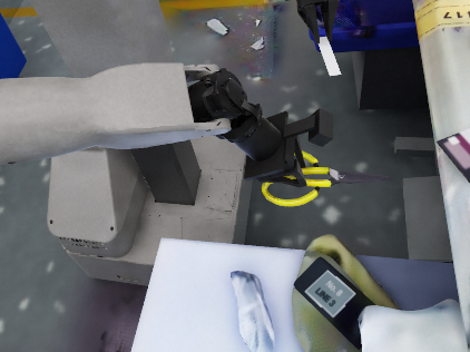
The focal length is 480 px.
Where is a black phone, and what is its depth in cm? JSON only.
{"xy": [350, 304], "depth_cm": 83.2}
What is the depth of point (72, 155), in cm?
128.9
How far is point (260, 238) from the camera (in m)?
1.501
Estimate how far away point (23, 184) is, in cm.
186.6
